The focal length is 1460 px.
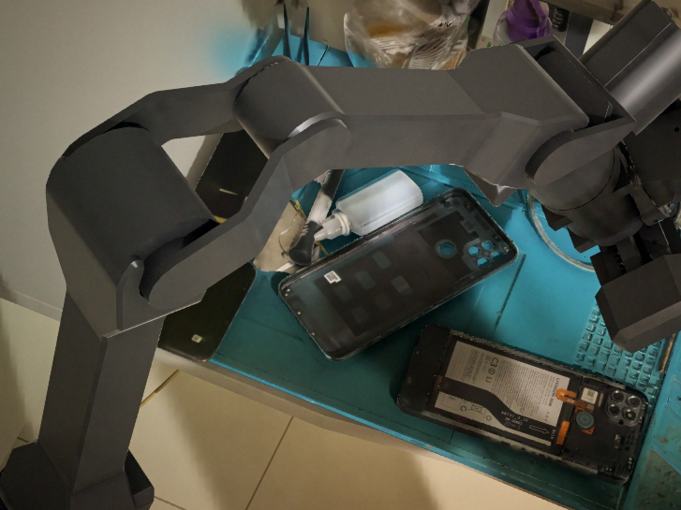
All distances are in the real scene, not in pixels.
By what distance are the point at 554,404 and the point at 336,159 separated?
0.40 meters

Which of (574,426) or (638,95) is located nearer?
(638,95)

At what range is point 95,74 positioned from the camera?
1.17 meters

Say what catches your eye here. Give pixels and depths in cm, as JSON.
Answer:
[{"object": "black phone back cover", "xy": [369, 274], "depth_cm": 107.5}, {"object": "open black phone", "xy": [584, 411], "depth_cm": 101.4}, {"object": "white dispensing bottle", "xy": [368, 210], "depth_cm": 108.2}]

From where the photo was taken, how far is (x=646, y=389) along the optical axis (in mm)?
1037

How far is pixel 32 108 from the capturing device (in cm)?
114.6

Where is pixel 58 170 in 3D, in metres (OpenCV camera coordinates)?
(-0.126, -0.038, 0.652)

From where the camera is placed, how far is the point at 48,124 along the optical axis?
1138mm

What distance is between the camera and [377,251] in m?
1.09

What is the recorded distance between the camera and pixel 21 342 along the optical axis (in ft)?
5.55

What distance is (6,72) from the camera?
3.819ft

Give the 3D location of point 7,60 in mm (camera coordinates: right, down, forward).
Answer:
(-267, -156, 1171)

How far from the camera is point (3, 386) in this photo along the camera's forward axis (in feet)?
5.54

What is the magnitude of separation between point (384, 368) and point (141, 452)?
32.65 inches

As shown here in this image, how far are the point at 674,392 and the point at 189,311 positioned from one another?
1.148ft

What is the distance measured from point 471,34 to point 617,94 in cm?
32.5

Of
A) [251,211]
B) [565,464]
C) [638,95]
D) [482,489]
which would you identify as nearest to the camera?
[251,211]

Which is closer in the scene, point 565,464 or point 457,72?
point 457,72
